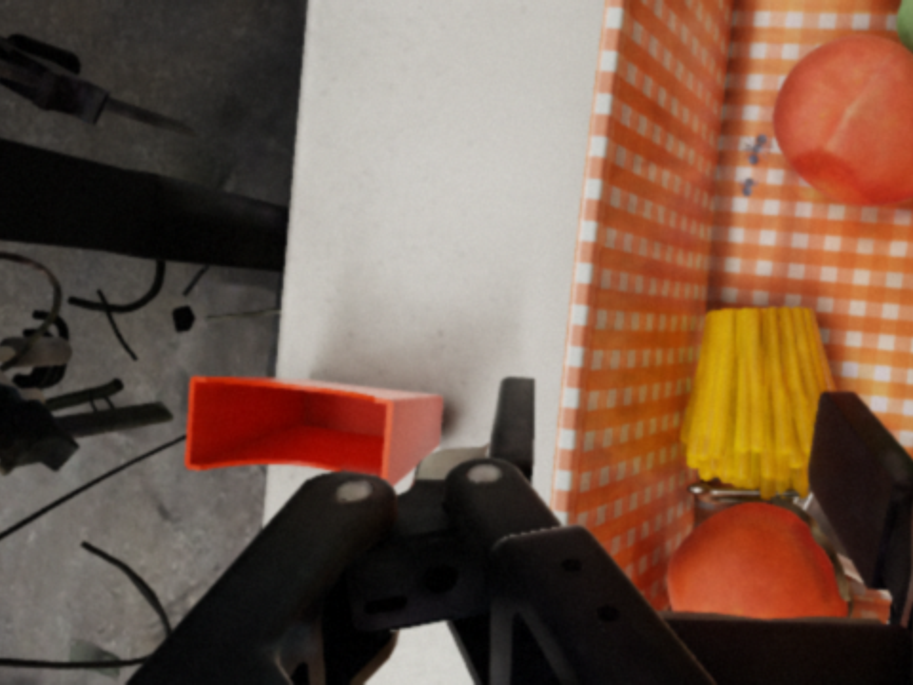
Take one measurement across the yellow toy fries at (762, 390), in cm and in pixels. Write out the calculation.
Physical span: about 6.0 cm
Opposite edges: (741, 486), (781, 308)
Apparent span = sqrt((781 - 741)^2 + (486 - 308)^2) = 182 px
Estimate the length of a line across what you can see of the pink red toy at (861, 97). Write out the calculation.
Physical span: about 4.9 cm
Opposite edges: (861, 34), (861, 205)
Apparent span = 205 - 34 = 171 px
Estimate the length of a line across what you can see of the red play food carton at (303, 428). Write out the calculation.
Physical span: about 8.7 cm
Opposite edges: (188, 419), (439, 440)
Apparent span = sqrt((439 - 188)^2 + (440 - 419)^2) = 252 px
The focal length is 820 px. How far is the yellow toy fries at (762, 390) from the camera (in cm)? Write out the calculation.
Depth = focal length * physical span / apparent span = 820 * 6.0 / 182 = 27.0 cm
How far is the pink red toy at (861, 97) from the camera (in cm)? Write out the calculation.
Depth = focal length * physical span / apparent span = 820 * 4.9 / 171 = 23.5 cm
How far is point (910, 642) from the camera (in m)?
0.10
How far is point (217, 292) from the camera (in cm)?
131.9
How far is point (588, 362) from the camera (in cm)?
21.1
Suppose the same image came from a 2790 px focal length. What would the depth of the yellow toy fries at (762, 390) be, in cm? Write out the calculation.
Depth = focal length * physical span / apparent span = 2790 * 6.0 / 182 = 92.0 cm
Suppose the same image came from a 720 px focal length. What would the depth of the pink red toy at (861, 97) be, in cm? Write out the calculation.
Depth = focal length * physical span / apparent span = 720 * 4.9 / 171 = 20.6 cm
